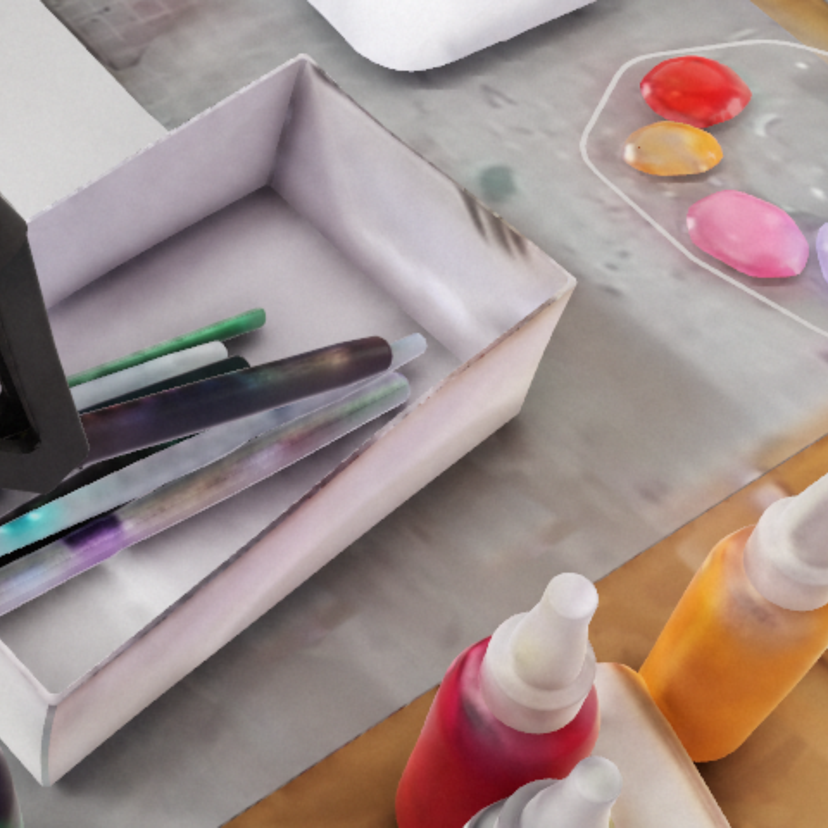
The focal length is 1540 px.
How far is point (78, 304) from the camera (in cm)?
43.0
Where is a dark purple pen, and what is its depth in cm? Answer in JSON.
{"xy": [249, 390], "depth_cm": 36.4}
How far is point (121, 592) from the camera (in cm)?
37.9
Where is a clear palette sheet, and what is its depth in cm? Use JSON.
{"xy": [740, 157], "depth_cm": 48.9}
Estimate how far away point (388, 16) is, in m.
0.487
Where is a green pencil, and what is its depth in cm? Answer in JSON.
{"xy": [237, 328], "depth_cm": 42.0}
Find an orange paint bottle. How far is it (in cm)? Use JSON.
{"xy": [713, 687], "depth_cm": 34.2}
